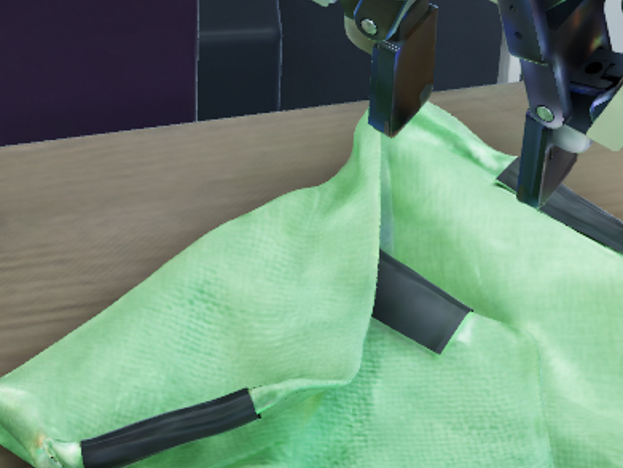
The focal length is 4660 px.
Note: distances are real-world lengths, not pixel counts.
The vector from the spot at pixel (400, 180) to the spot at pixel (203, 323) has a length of 0.3 feet.
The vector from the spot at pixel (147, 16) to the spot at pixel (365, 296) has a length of 1.1 feet.
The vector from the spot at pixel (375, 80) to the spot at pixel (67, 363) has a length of 0.4 feet.
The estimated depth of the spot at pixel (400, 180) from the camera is 4.5 feet.
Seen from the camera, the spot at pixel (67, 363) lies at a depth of 4.3 feet.
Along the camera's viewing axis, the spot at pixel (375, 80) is 4.2 feet out.
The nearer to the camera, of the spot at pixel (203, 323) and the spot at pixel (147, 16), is the spot at pixel (203, 323).
